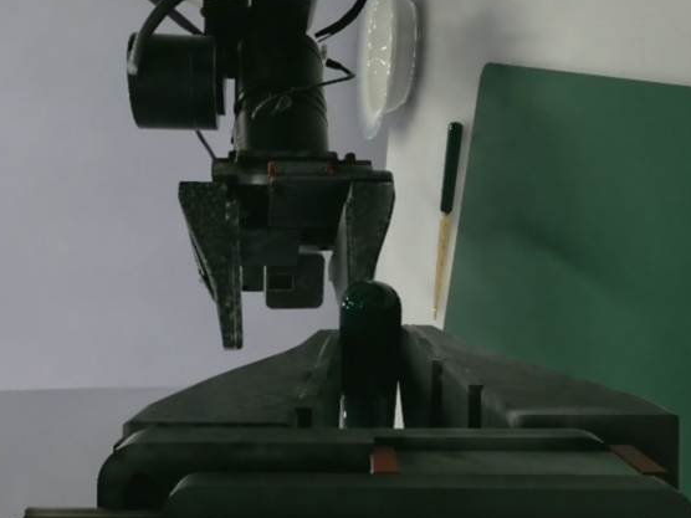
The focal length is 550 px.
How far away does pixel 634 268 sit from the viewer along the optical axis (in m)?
0.26

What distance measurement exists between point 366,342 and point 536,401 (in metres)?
0.06

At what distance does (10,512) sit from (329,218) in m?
0.64

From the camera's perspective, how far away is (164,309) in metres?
0.88

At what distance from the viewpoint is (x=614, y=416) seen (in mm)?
70

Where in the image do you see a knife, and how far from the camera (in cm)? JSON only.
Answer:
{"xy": [453, 131], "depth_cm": 47.6}

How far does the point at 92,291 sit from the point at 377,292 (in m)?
0.83

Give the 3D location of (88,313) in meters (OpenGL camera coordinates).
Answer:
(-0.405, -0.086, -0.866)

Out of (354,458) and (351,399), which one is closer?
(354,458)

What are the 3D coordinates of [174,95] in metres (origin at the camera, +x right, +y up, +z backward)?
(-0.099, 0.095, -0.314)

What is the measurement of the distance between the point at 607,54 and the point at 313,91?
161mm

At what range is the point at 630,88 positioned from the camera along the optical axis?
26.3 centimetres

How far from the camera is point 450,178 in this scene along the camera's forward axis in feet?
1.61

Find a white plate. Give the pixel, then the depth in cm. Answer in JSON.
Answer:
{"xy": [394, 35], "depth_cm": 56.5}

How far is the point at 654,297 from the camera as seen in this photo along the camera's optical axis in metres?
0.25

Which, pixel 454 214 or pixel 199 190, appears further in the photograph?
pixel 454 214

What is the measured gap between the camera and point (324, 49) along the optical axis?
352mm

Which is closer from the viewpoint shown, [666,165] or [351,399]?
[351,399]

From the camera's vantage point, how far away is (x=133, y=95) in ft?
1.02
